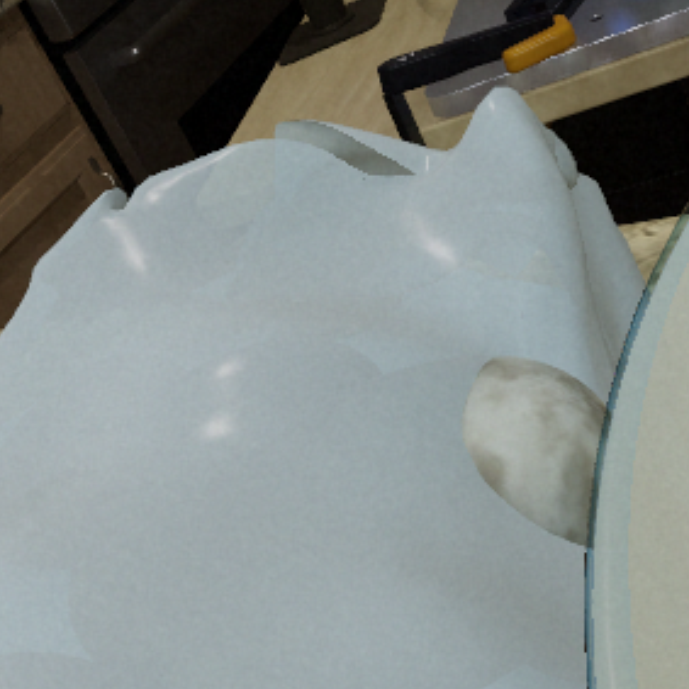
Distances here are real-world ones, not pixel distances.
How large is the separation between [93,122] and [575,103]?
1.184m

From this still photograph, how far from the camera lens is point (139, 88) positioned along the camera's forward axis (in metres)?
1.742

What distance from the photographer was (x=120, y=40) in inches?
67.64

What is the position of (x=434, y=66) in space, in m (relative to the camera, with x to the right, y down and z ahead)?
(0.046, -0.144, 0.637)

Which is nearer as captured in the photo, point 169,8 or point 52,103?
point 52,103

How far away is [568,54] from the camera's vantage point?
634mm

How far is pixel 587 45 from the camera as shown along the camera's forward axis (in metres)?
0.629

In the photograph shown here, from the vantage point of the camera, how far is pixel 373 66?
798 millimetres

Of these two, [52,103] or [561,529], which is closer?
[561,529]

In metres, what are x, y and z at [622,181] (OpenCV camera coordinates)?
(0.263, -0.154, 1.173)

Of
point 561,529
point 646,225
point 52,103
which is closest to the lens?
point 561,529

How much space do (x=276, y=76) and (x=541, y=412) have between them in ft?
2.435

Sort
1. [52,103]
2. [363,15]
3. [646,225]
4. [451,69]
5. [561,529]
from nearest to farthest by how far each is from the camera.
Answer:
[561,529] → [646,225] → [451,69] → [363,15] → [52,103]

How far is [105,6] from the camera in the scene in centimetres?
168.9

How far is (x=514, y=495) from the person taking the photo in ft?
0.537

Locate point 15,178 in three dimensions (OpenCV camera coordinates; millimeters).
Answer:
(-444, -223, 1590)

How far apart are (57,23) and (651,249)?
1430 mm

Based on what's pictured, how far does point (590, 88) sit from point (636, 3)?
0.050 meters

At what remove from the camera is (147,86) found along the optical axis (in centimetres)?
175.5

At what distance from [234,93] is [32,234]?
47.7 centimetres

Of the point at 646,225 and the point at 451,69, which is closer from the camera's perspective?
the point at 646,225

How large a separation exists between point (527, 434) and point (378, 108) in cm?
58.3

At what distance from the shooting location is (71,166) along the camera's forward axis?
165.1cm
